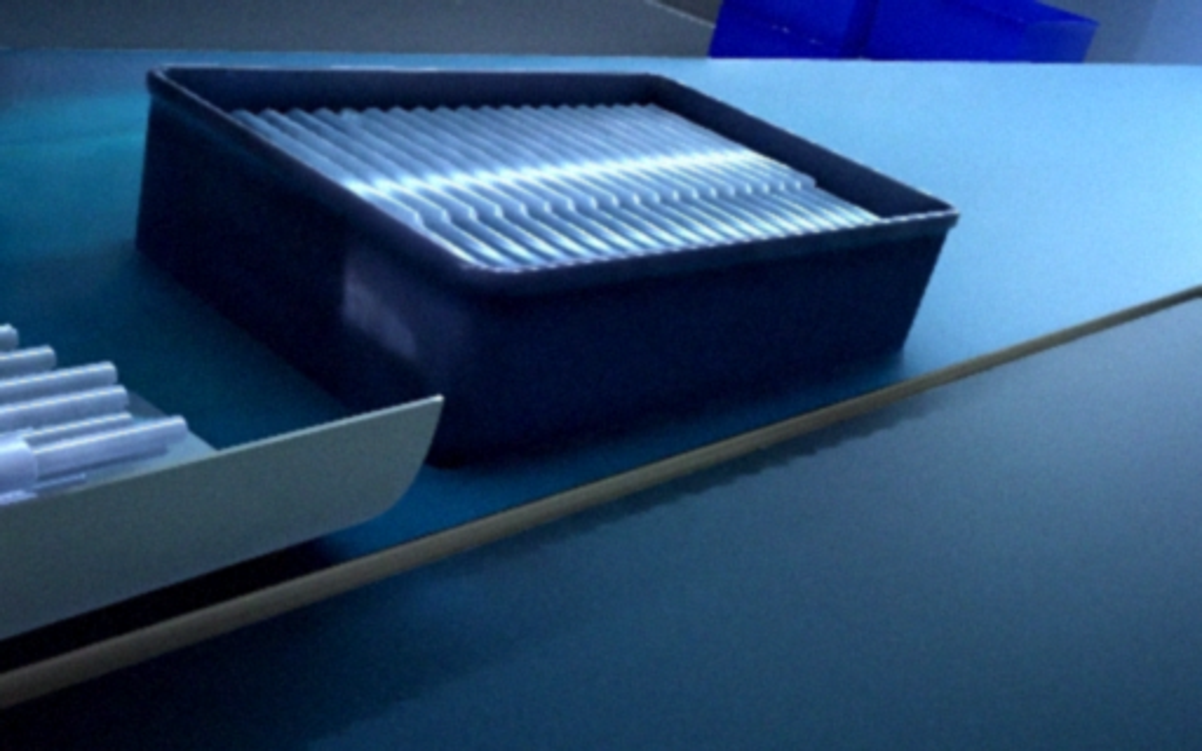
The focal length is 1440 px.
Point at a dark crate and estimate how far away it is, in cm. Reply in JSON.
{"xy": [362, 217], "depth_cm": 39.8}
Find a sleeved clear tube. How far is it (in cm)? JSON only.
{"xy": [24, 456], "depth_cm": 29.4}
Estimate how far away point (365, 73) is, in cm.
52.9
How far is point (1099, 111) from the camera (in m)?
1.299
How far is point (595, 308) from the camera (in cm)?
41.5
